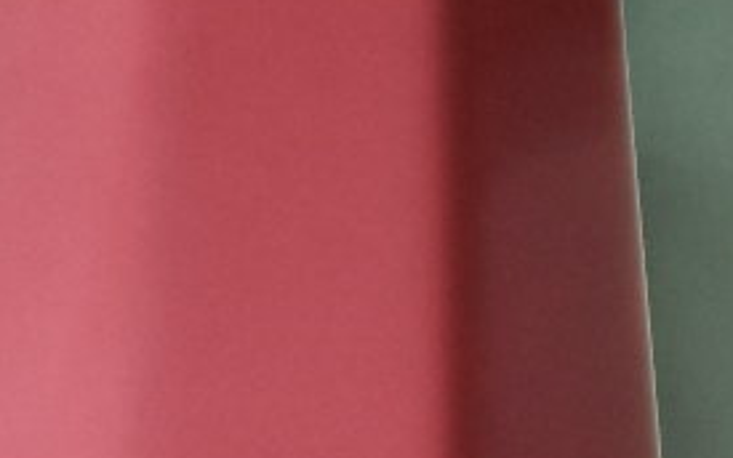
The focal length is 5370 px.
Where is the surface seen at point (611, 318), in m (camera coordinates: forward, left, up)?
(0.496, -0.023, -0.008)

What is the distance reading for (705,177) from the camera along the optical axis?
0.566 metres

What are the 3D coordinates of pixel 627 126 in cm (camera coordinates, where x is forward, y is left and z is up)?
(51.1, -2.5, 1.0)

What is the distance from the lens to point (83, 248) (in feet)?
1.579

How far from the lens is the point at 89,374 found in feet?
1.552

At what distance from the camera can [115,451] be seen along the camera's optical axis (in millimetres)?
467

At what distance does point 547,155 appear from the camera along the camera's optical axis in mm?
497

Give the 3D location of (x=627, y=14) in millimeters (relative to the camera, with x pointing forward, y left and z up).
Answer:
(572, -28, 23)

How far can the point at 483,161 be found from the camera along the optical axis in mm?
489

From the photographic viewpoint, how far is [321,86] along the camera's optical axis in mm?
488

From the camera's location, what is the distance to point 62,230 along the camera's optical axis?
484mm

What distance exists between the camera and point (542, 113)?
49.9cm
